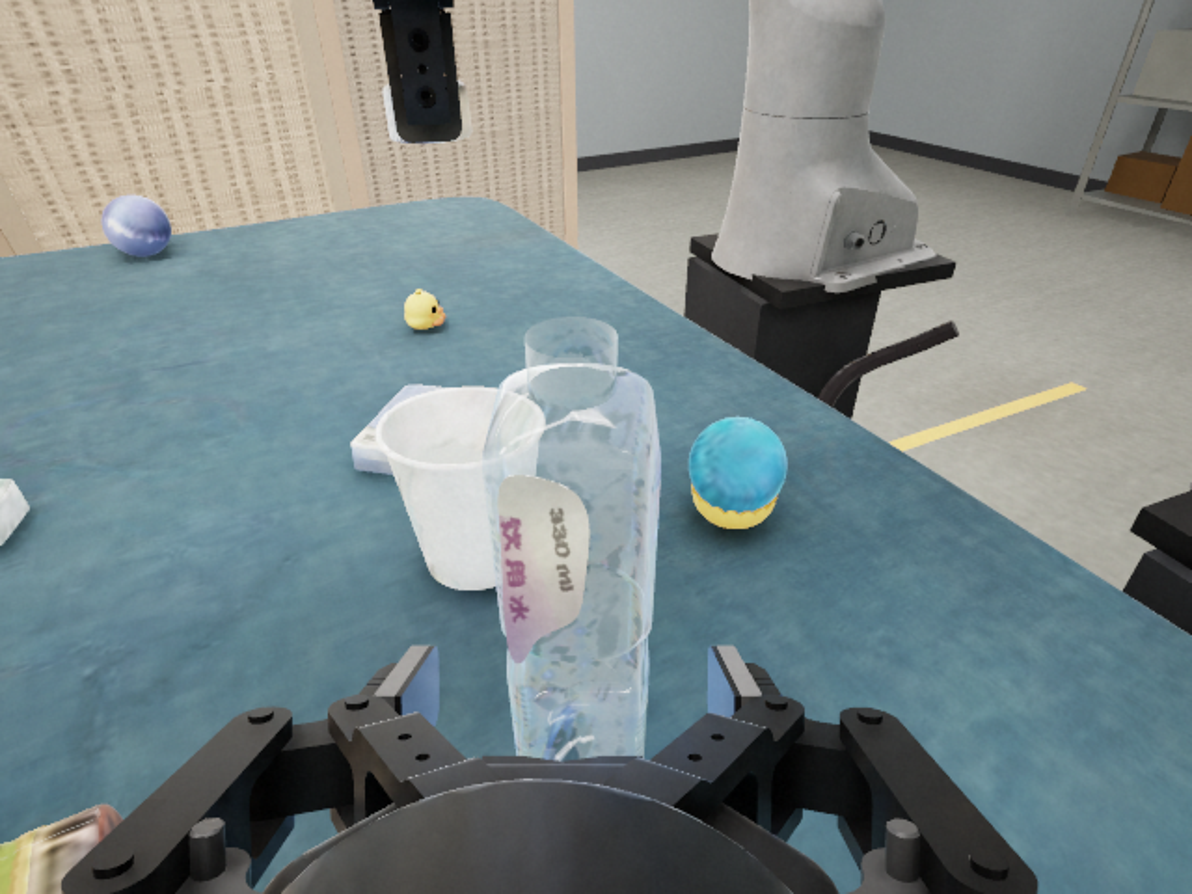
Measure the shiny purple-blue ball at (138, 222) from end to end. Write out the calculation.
True size ≈ 6.0 cm
Opposite edges: (115, 246), (157, 205)
Apparent size = √((157 - 115)² + (246 - 205)²) = 59 px
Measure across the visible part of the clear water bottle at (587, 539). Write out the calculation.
True size ≈ 4.6 cm
Opposite edges: (490, 539), (657, 539)
Apparent size = 657 - 490 = 167 px
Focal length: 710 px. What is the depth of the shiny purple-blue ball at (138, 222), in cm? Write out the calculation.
Depth = focal length × true size / apparent size = 710 × 6.0 / 59 = 72.2 cm
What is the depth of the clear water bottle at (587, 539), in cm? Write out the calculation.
Depth = focal length × true size / apparent size = 710 × 4.6 / 167 = 19.6 cm
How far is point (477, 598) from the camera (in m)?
0.343
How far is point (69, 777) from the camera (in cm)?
26.8
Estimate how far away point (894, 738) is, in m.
0.140
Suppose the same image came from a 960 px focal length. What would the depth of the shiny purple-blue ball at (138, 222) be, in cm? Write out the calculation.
Depth = focal length × true size / apparent size = 960 × 6.0 / 59 = 97.6 cm
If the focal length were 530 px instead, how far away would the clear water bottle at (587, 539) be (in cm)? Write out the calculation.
Depth = focal length × true size / apparent size = 530 × 4.6 / 167 = 14.6 cm
